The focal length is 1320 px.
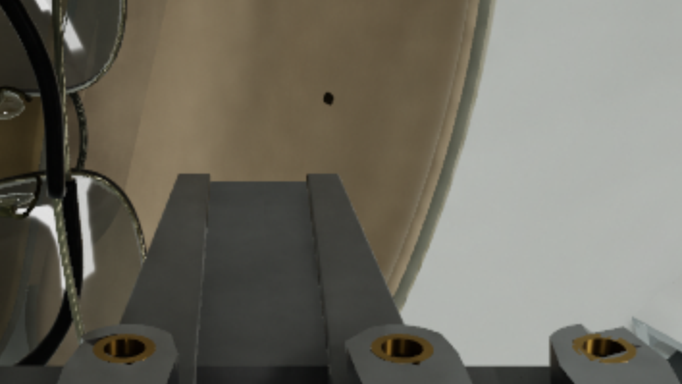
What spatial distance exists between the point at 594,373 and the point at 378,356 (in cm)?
2.0

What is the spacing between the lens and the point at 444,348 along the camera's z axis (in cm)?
12.8

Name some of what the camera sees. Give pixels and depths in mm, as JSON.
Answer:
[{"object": "thin metal framed glasses", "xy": [6, 4], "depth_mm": 224}]

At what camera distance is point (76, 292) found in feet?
0.828

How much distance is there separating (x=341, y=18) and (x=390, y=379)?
15.9cm

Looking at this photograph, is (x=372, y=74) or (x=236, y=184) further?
(x=372, y=74)

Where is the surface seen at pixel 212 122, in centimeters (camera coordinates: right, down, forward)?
(-2.8, -1.5, 29.1)

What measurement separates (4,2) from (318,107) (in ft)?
0.260

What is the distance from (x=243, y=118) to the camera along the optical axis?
0.291m

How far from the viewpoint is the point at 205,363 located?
0.136 meters

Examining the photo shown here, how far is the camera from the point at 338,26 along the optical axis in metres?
0.273

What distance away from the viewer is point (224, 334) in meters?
0.142

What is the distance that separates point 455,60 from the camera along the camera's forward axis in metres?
0.247

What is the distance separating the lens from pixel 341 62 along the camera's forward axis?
0.902 ft

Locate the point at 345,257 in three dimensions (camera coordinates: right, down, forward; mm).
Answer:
(1, 8, 160)

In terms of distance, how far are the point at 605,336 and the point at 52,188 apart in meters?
0.134
